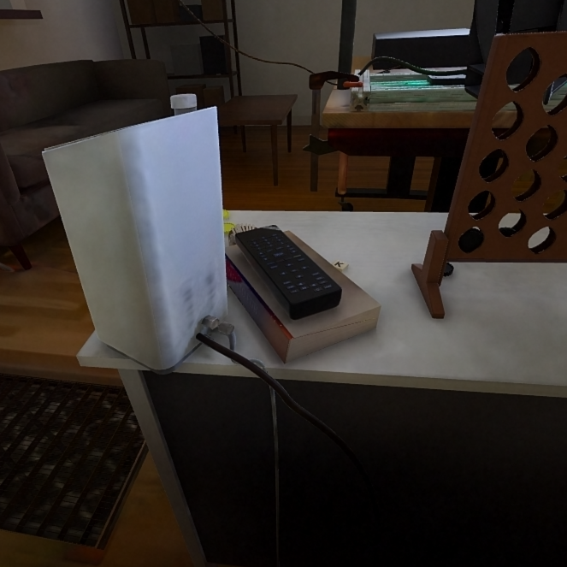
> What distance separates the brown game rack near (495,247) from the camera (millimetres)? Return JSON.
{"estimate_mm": 392}
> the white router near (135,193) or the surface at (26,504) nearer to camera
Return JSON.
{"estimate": "white router near (135,193)"}
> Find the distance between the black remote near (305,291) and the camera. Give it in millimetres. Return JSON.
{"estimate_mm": 350}
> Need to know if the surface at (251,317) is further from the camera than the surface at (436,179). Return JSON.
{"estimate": false}
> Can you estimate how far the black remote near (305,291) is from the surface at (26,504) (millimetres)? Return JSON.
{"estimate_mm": 965}
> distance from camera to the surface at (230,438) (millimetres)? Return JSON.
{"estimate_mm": 425}
